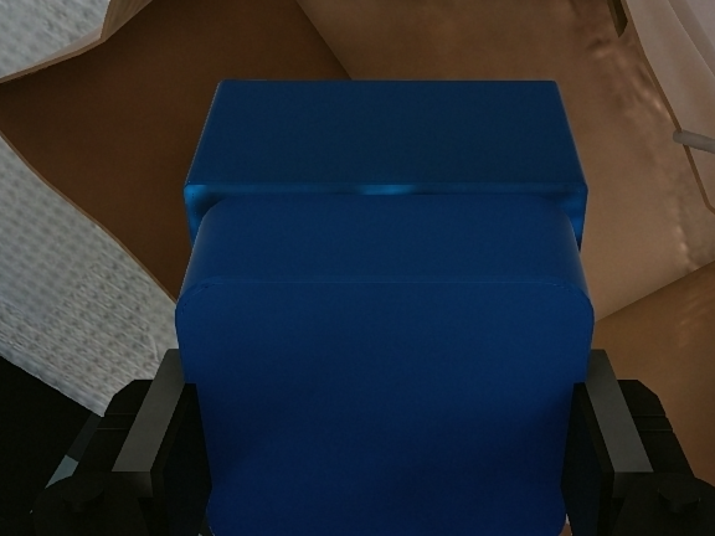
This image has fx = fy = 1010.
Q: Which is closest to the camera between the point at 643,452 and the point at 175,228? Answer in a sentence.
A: The point at 643,452 is closer.
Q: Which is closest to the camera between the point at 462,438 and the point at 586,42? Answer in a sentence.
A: The point at 462,438 is closer.
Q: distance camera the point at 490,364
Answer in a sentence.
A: It's roughly 148 mm from the lens.
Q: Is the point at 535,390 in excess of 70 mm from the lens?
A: yes
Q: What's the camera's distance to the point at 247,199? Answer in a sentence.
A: It's 157 mm away.
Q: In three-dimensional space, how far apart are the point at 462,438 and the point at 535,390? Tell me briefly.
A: Estimated: 15 mm.
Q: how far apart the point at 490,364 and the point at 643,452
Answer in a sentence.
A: I get 26 mm.
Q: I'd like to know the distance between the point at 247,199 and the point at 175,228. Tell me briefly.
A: Just about 120 mm.
